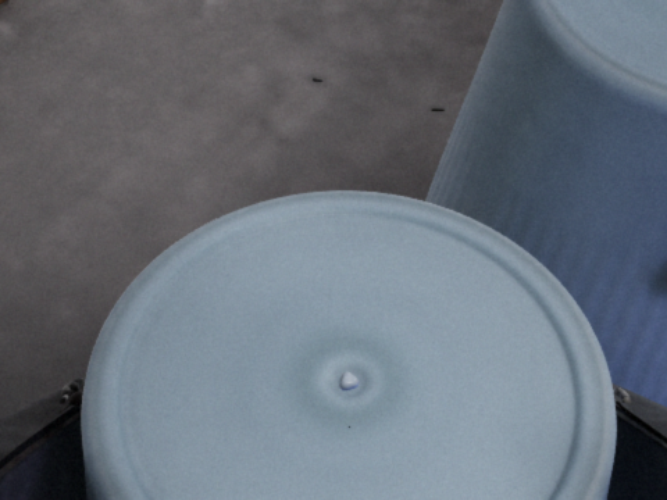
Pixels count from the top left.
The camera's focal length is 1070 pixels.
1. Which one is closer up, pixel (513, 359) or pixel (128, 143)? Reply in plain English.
Between pixel (513, 359) and pixel (128, 143), the one more in the foreground is pixel (513, 359).
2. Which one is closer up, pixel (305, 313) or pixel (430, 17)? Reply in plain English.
Between pixel (305, 313) and pixel (430, 17), the one more in the foreground is pixel (305, 313).
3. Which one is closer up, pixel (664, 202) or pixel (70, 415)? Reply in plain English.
Between pixel (664, 202) and pixel (70, 415), the one more in the foreground is pixel (70, 415).
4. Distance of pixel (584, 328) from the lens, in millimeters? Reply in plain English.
The range from the camera to pixel (584, 328) is 120 mm.
